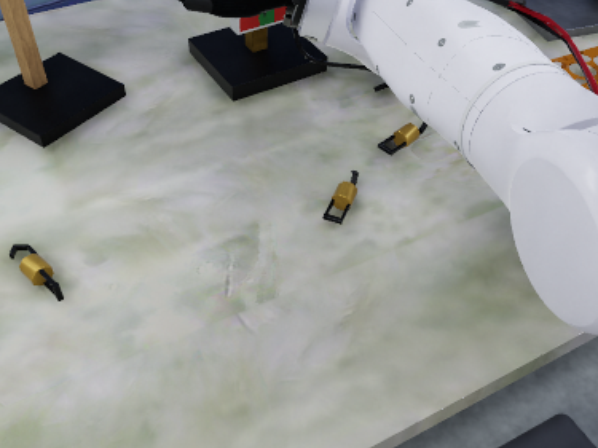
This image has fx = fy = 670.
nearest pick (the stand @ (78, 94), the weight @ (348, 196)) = The weight
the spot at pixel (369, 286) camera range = 591 mm
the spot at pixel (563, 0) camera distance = 932 mm
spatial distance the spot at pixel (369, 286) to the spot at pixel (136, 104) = 360 mm
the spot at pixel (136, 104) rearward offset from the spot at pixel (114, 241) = 146 mm
